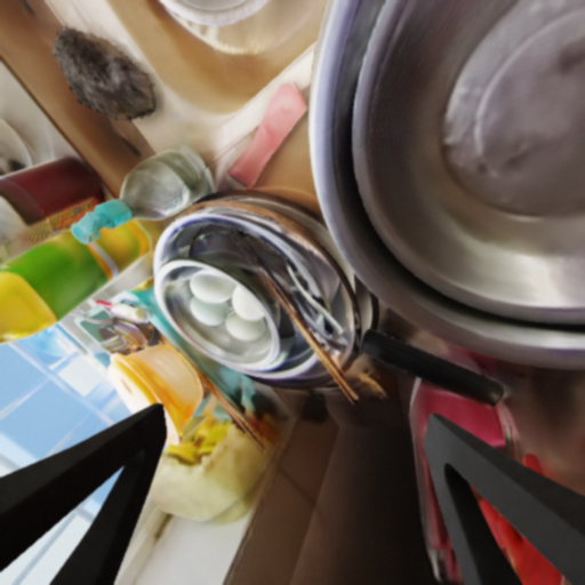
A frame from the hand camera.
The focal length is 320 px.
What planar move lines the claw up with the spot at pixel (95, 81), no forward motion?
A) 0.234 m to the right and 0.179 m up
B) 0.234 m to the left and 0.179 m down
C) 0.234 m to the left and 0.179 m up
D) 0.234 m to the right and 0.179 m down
C) 0.234 m to the left and 0.179 m up
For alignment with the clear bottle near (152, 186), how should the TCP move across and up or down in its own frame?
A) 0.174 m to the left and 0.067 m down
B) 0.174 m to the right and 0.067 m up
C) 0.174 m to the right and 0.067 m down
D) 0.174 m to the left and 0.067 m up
D) 0.174 m to the left and 0.067 m up
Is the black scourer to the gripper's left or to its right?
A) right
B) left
B) left
